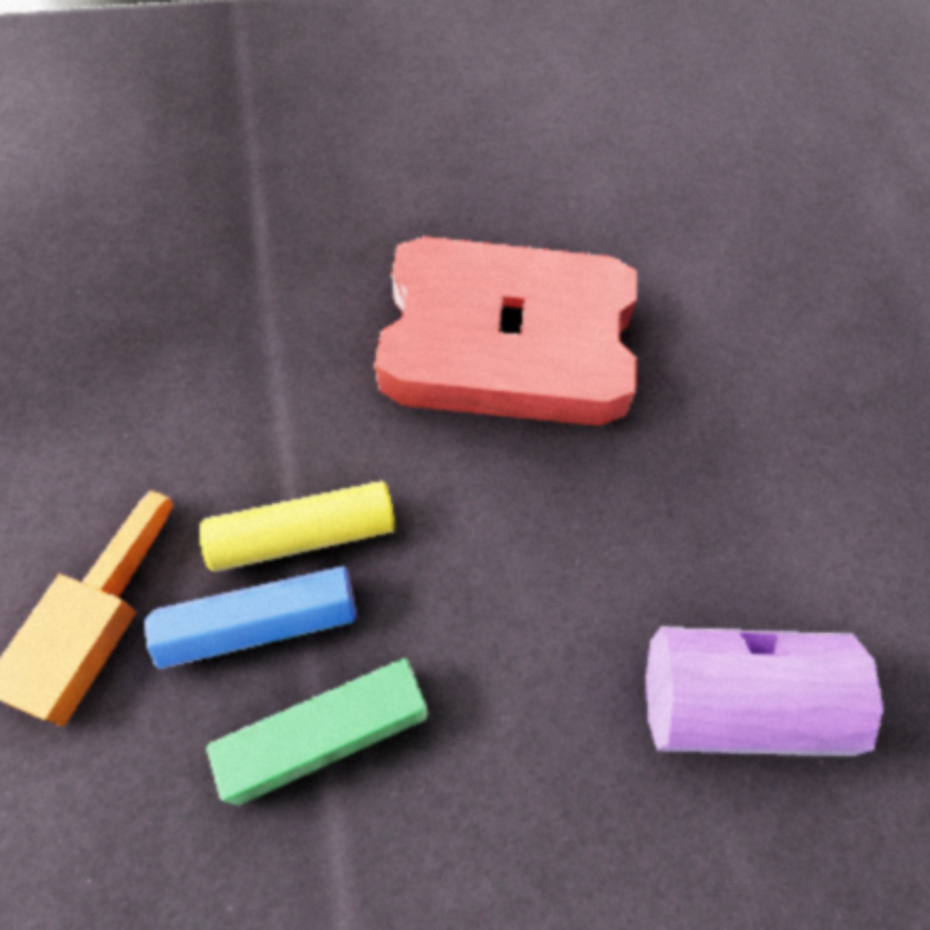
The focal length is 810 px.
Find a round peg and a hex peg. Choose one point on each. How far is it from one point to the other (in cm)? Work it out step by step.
Round peg: at (234, 550), depth ~ 23.0 cm
Hex peg: at (196, 640), depth ~ 21.7 cm
Gap in the image plane ~ 2.3 cm
Depth gap = 23.0 - 21.7 = 1.3 cm
Distance = sqrt(gap in the image plane**2 + depth gap**2) = sqrt(2.3**2 + 1.3**2) = 2.6 cm
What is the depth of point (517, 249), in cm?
28.5
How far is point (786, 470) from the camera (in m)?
0.271
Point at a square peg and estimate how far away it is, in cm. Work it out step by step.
Pixel: (317, 729)
Edge pixels: (214, 778), (417, 688)
Apparent span = sqrt((417 - 214)**2 + (778 - 688)**2) = 222 px
Physical span ~ 5.4 cm
Distance from the camera = focal length * physical span / apparent span = 810 * 5.4 / 222 = 19.7 cm
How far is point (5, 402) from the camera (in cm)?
26.2
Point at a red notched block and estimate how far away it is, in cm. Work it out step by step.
Pixel: (529, 376)
Edge pixels: (399, 319), (619, 342)
Apparent span = sqrt((619 - 399)**2 + (342 - 319)**2) = 221 px
Physical span ~ 7.3 cm
Distance from the camera = focal length * physical span / apparent span = 810 * 7.3 / 221 = 26.8 cm
